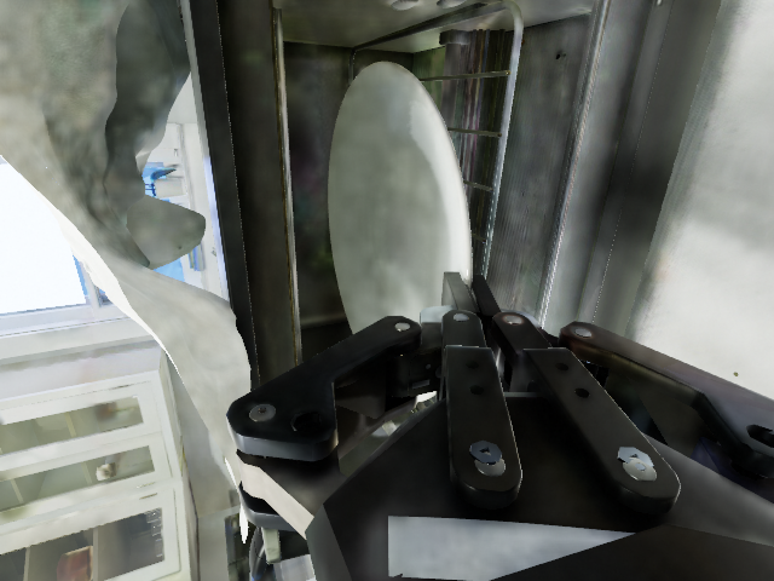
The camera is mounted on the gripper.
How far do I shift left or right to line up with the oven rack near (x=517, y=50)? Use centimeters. To be in line with the oven rack near (x=517, y=50), the fingertips should slide 2.2 centimeters right.
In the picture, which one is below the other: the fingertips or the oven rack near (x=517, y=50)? In the picture, the fingertips are below the oven rack near (x=517, y=50).
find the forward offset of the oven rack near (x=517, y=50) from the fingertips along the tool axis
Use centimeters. Projected onto the approach axis, the distance from the fingertips to the oven rack near (x=517, y=50) comes to 4.1 centimeters.
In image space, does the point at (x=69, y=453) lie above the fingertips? No.
